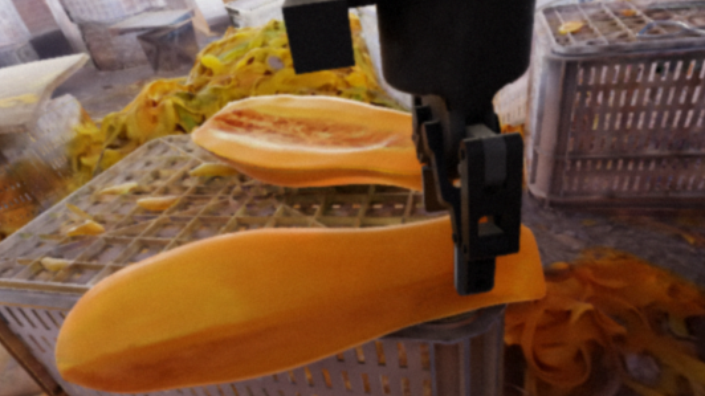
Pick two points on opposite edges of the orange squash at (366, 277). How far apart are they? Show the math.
Real size ≈ 31.8 cm
Edges: (55, 347), (535, 240)
Size in pixels = √((535 - 55)² + (347 - 240)²) = 492 px
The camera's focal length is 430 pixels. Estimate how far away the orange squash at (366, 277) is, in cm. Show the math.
Distance = focal length × real size / size in pixels = 430 × 31.8 / 492 = 27.8 cm
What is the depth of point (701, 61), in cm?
61.2
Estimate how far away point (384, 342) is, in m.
0.298
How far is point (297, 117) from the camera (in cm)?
46.0
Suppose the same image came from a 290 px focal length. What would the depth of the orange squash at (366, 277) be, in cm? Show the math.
Distance = focal length × real size / size in pixels = 290 × 31.8 / 492 = 18.7 cm
